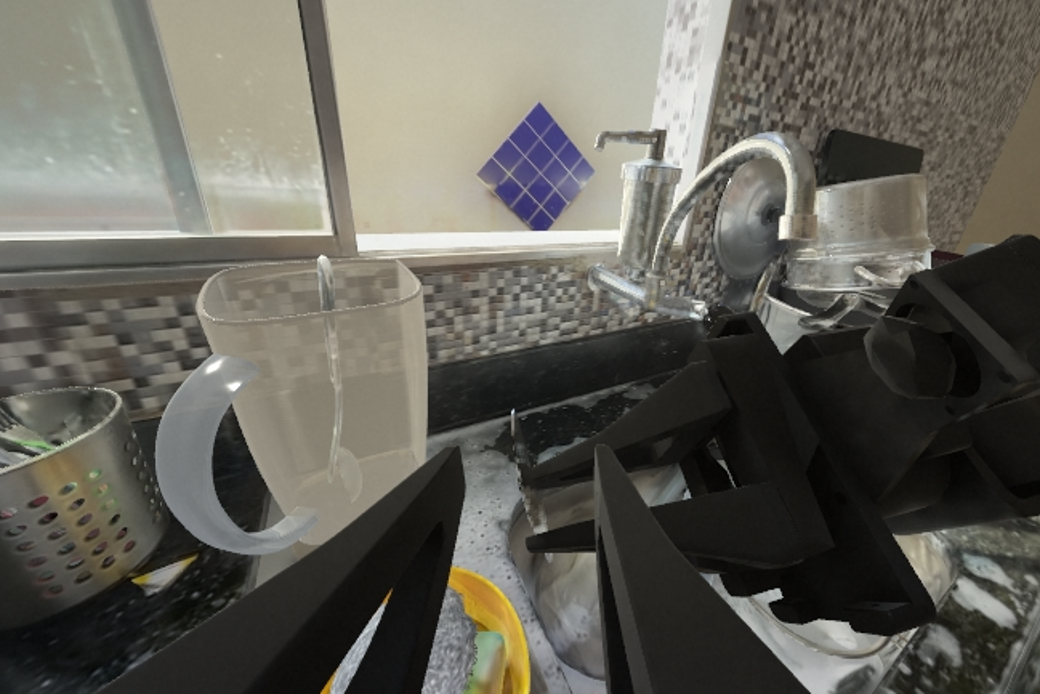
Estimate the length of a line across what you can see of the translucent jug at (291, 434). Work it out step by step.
True size ≈ 24.5 cm
Edge pixels: (291, 263), (291, 549)
Size in pixels = 549 - 263 = 286 px
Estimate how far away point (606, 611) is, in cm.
6.6
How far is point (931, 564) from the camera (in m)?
0.45
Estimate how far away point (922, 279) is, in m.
0.07
